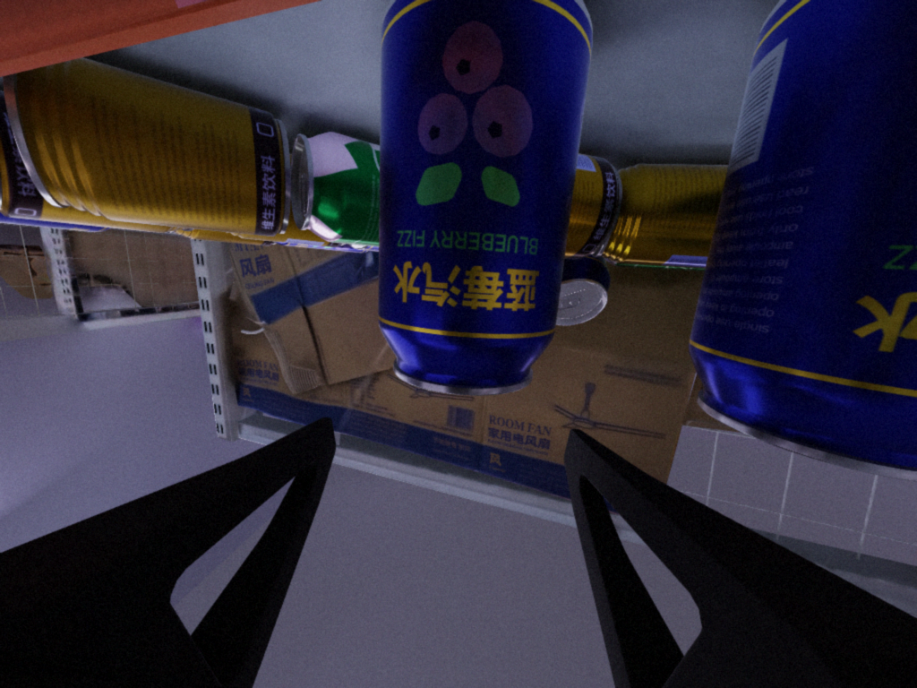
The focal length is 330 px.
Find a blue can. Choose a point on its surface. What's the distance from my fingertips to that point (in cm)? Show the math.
Where the fingertips would meet: pixel (450, 438), depth ≈ 11.4 cm
Blue can: pixel (514, 138), depth ≈ 8.3 cm
Ahead = object depth − fingertip depth = 8.3 − 11.4 = -3.1 cm
Right of the fingertips ≈ 1.7 cm
Down from the fingertips ≈ -8.5 cm
Distance = √(ahead² + right² + down²) = √((-3.1)² + 1.7² + (-8.5)²) = 9.2 cm
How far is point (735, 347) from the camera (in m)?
0.09
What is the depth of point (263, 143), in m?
0.16
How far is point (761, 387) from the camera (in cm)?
8.2
